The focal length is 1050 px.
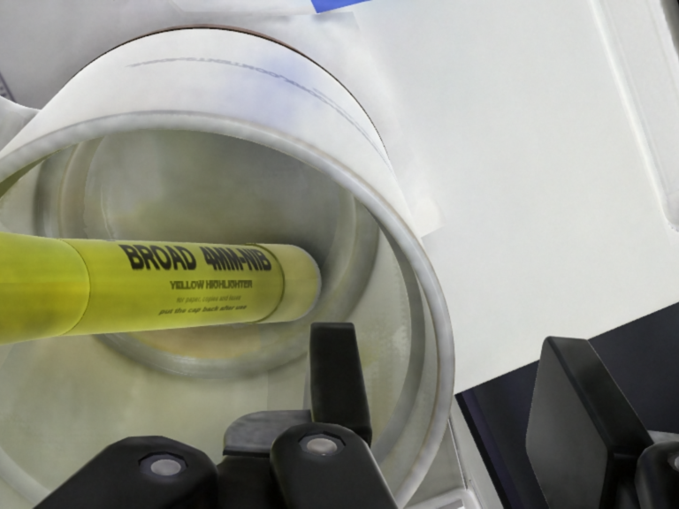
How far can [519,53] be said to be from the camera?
266mm

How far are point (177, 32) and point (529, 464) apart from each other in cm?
31.1

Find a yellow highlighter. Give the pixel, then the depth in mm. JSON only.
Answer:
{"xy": [175, 296], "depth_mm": 191}

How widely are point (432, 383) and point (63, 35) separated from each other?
141mm

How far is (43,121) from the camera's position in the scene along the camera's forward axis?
168 mm

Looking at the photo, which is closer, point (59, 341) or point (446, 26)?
point (59, 341)

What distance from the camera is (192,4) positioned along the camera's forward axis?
25.7 centimetres

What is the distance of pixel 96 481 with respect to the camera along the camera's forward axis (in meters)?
0.114

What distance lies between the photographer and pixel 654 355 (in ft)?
1.596

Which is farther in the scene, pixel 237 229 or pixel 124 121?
pixel 237 229

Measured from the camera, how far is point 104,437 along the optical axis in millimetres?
214

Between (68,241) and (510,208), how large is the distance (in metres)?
0.143

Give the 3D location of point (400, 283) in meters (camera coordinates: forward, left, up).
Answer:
(0.196, -0.011, -0.005)

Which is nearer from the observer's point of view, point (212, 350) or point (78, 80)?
point (78, 80)

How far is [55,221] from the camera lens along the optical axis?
0.776 feet

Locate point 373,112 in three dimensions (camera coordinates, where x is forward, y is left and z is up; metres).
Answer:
(0.265, -0.009, 0.036)

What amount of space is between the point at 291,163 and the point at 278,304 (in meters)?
0.037

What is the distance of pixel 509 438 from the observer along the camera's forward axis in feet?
1.533
